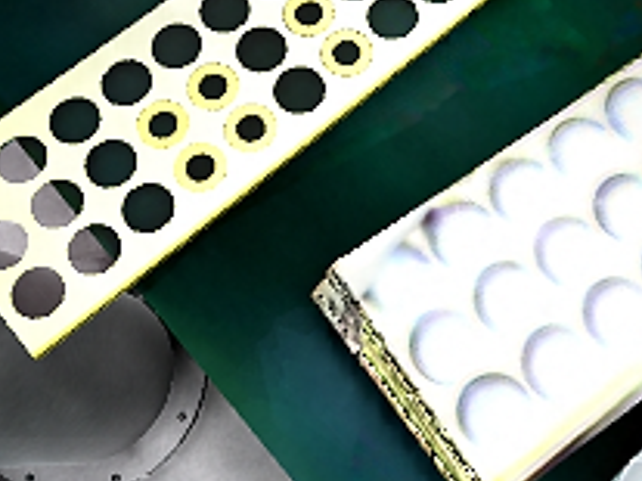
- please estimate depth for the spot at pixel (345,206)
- 298mm.
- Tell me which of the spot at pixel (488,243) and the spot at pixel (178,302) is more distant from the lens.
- The spot at pixel (178,302).
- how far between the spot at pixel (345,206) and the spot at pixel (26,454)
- 396mm.
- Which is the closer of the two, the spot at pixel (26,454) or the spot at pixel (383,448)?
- The spot at pixel (383,448).
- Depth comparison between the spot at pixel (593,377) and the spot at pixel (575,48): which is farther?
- The spot at pixel (575,48).
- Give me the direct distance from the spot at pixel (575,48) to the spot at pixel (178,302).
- 217mm.
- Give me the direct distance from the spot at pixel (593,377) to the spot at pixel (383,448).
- 94mm.
